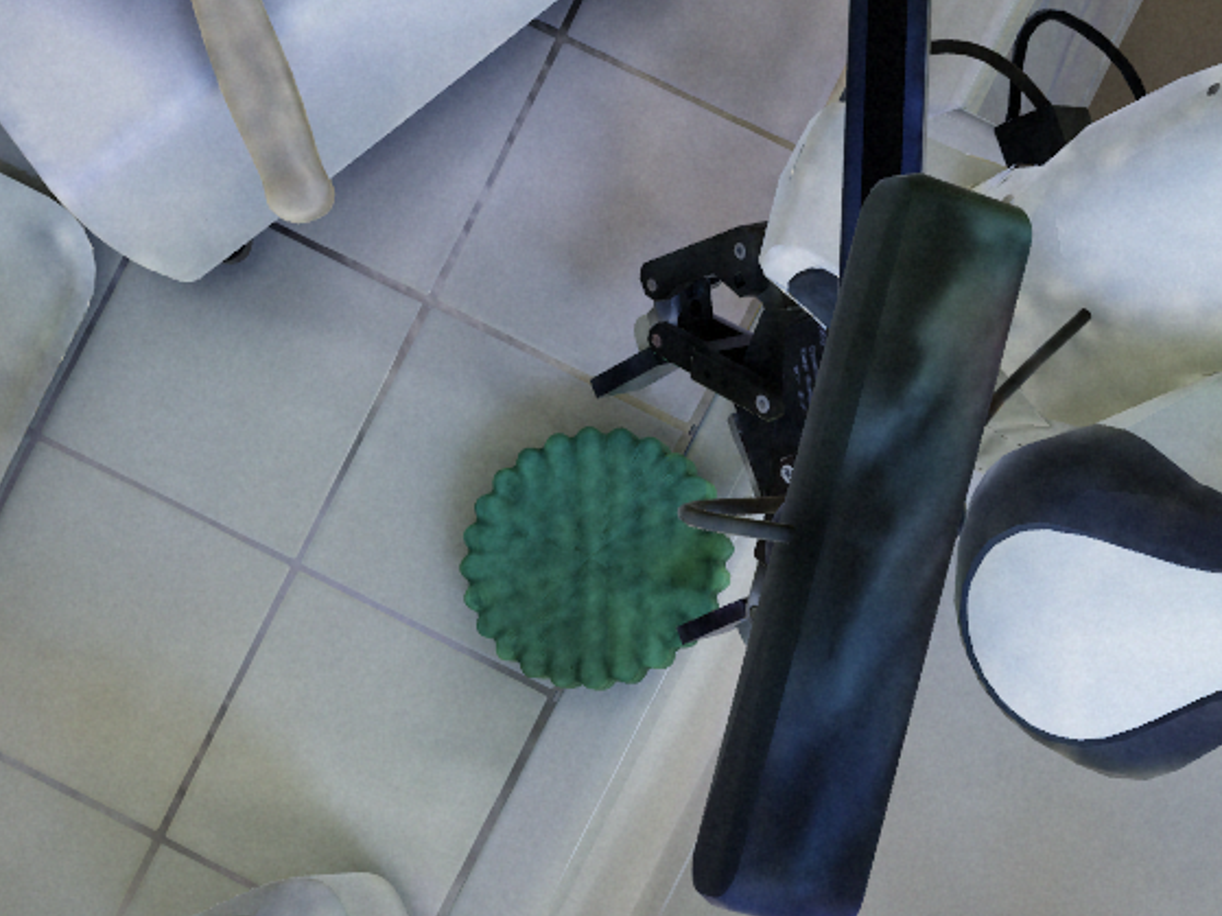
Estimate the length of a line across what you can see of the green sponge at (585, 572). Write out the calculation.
True size ≈ 9.7 cm
Edge pixels: (522, 672), (666, 446)
Size in the image = √((666 - 522)² + (672 - 446)²) = 268 px
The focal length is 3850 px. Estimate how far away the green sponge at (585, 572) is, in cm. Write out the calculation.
Distance from the camera = focal length · true size / size in the image = 3850 · 9.7 / 268 = 139.3 cm
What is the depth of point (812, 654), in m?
0.862
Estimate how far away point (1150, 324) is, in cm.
112.3
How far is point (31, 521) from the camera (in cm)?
144.9
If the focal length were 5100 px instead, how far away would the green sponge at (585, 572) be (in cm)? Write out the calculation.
Distance from the camera = focal length · true size / size in the image = 5100 · 9.7 / 268 = 184.6 cm
